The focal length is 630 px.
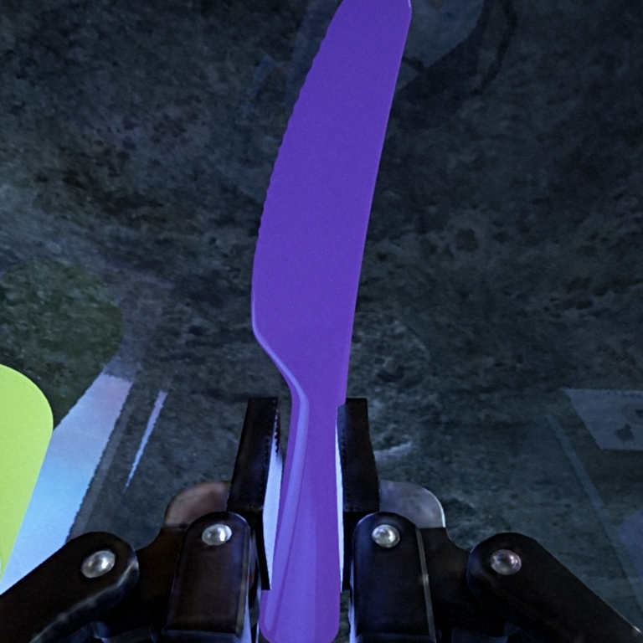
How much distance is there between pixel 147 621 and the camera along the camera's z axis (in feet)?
0.34

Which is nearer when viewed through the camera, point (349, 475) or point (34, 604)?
point (34, 604)

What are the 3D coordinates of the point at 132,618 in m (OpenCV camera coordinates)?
(-0.030, 0.047, 0.101)

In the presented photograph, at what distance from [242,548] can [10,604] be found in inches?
1.37

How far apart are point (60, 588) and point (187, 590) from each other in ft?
0.06

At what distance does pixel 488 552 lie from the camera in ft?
0.34

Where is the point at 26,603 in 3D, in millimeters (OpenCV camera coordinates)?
(-44, 42, 94)

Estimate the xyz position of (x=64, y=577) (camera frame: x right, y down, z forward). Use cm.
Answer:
(-4.0, 4.0, 9.8)

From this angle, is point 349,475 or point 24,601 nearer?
point 24,601

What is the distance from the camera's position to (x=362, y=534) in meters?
0.11

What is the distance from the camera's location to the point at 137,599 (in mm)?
101

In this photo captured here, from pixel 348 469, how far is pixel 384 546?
0.02 m

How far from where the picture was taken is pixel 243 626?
0.09 metres

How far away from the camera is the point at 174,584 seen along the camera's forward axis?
9.7 centimetres

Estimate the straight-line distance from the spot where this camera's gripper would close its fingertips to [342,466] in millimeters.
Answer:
28

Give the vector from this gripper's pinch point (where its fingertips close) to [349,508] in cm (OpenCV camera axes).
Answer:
(0.8, 0.8, -3.6)

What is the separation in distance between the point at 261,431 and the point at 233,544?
0.03 m

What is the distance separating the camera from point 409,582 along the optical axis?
9.7 centimetres

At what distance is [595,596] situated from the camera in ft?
0.31

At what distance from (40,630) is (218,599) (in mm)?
25

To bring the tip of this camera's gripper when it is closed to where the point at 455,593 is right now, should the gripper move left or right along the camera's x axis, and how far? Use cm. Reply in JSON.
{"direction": "right", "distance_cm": 2.5}

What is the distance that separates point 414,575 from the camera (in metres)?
0.10

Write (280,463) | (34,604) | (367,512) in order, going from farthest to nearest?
(280,463) > (367,512) > (34,604)

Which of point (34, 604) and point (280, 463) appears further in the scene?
point (280, 463)

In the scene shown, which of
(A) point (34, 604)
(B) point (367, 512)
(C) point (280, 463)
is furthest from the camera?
(C) point (280, 463)
